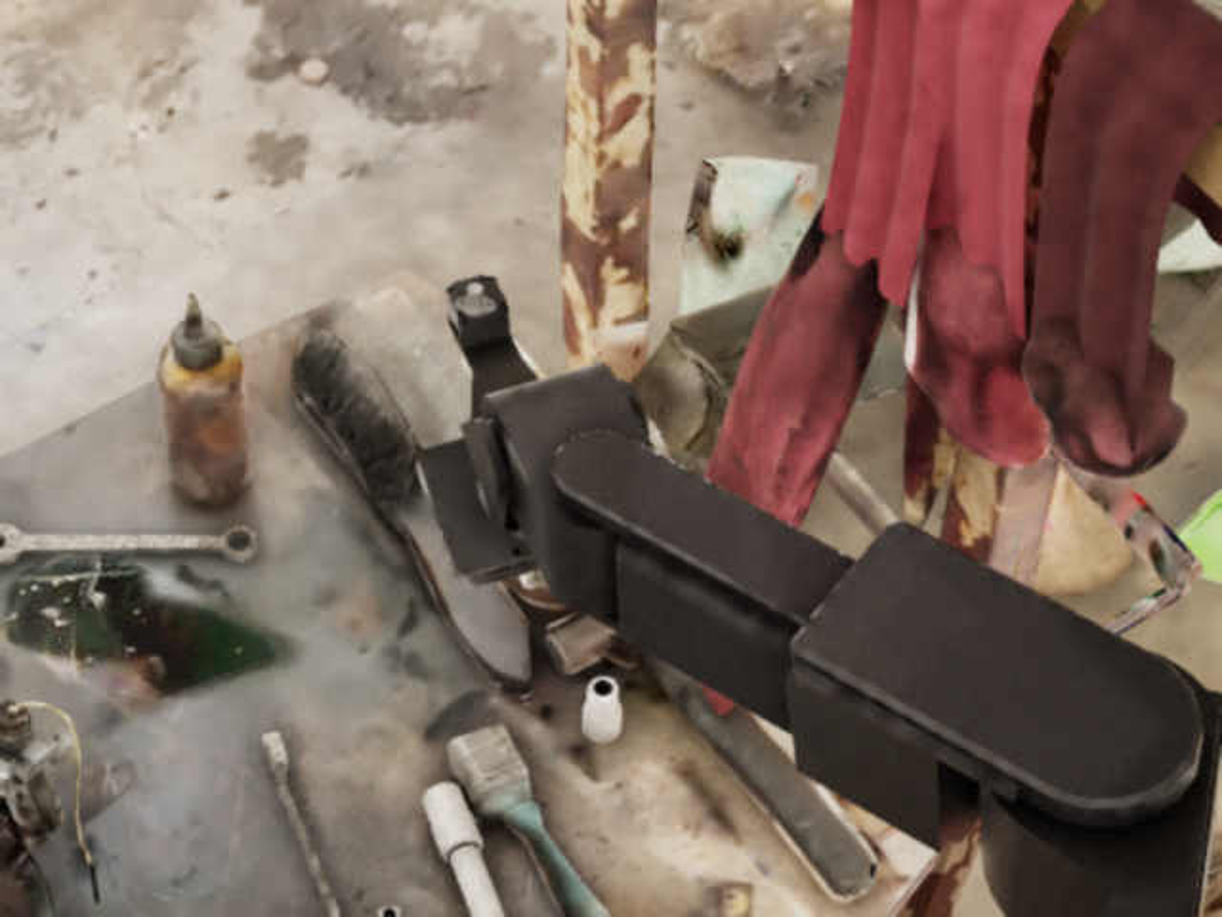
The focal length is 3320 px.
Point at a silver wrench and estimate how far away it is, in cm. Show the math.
Position in the image: (161, 543)
Endpoints: (6, 544), (257, 544)
Size in pixels = 257 - 6 = 251 px
Physical size ≈ 14.0 cm
Depth = focal length × physical size / size in pixels = 3320 × 14.0 / 251 = 185.2 cm
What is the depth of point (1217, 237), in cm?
137.0
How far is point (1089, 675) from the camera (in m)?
1.334
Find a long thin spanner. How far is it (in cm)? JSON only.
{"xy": [281, 765], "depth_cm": 174.9}
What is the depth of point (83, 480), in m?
1.888
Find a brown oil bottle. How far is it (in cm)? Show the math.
Position in the image: (201, 388)
Endpoints: (160, 414), (245, 406)
Size in pixels = √((245 - 160)² + (414 - 406)²) = 85 px
Physical size ≈ 4.7 cm
Depth = focal length × physical size / size in pixels = 3320 × 4.7 / 85 = 183.6 cm
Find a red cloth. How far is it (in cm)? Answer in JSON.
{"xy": [1137, 75], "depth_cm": 126.3}
